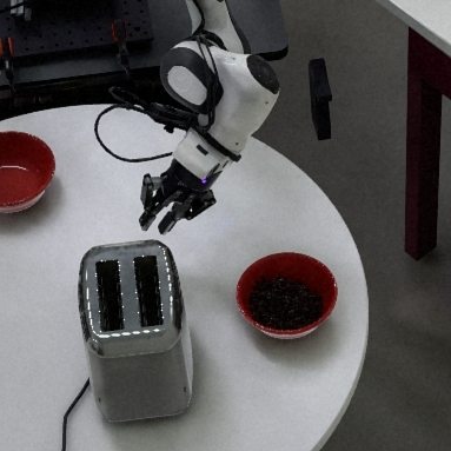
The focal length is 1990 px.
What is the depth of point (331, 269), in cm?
331.4
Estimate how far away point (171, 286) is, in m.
3.05
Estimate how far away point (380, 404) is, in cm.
405.8
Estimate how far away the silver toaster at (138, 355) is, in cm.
310.3
